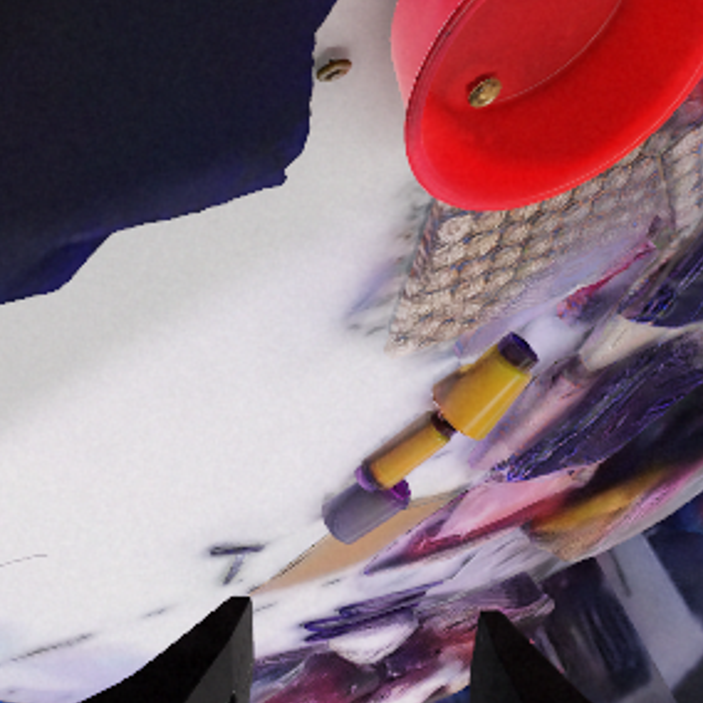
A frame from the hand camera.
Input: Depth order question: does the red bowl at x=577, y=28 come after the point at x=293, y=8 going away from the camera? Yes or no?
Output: Yes.
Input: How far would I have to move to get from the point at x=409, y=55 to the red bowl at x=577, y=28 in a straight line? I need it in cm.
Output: 11.4 cm.
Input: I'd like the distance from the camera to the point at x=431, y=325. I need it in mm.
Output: 503 mm.
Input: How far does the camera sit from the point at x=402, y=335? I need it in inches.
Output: 19.6 in.
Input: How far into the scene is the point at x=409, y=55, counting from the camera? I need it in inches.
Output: 10.4 in.
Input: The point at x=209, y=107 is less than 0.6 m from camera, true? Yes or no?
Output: Yes.
